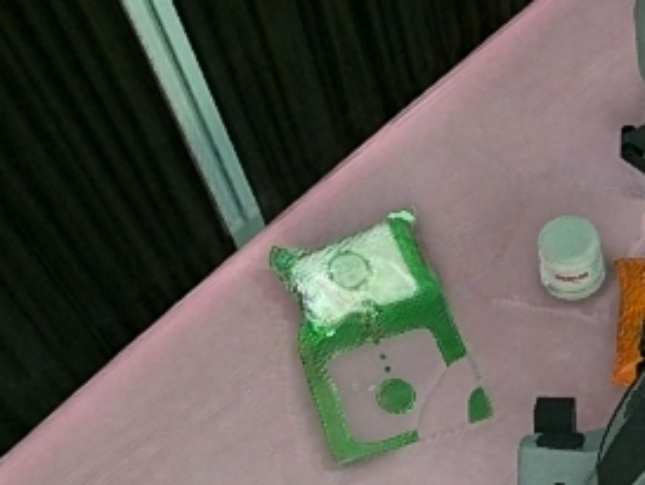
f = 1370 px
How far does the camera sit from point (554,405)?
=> 88.2 centimetres from the camera.
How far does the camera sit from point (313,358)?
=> 113.5 centimetres from the camera.
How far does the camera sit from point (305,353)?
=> 114.0 centimetres from the camera.
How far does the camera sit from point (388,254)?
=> 116.0 centimetres from the camera.
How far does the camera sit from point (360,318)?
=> 115.0 centimetres from the camera.
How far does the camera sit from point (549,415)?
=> 87.4 centimetres from the camera.
